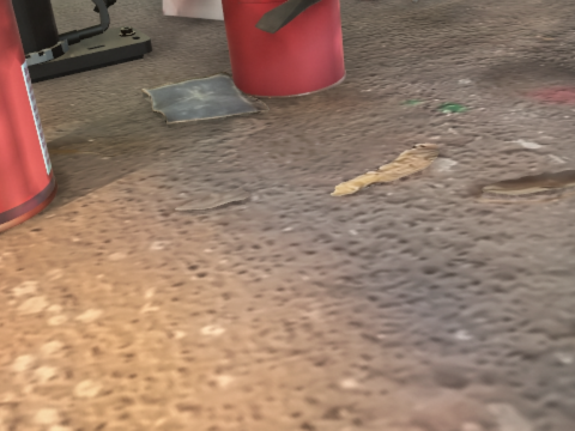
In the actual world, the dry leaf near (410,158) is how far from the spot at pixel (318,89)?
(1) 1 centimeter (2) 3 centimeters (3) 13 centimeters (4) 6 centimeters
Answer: 3
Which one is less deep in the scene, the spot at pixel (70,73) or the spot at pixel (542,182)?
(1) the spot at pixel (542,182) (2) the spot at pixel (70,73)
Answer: 1
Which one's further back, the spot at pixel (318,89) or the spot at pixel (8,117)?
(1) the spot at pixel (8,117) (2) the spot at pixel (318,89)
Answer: 2
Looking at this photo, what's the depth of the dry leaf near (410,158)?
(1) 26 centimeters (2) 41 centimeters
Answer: 2
